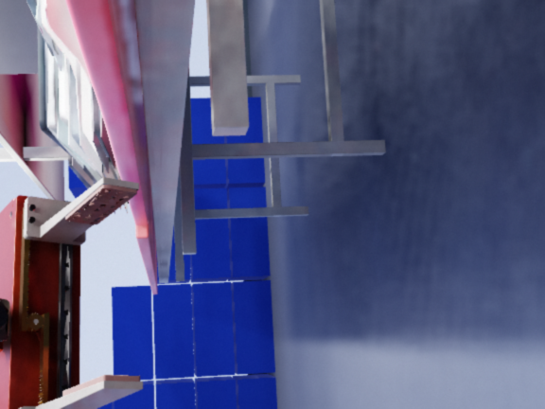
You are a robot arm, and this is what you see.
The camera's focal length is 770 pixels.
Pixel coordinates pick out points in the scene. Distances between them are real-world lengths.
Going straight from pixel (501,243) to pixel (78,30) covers 1.3m.
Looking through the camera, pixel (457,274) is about 1.9m away.
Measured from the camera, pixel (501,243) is 1.6m away.
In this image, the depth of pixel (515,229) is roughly 1.6m.
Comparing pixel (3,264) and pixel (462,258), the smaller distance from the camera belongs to pixel (3,264).
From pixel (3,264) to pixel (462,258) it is 1.5m.
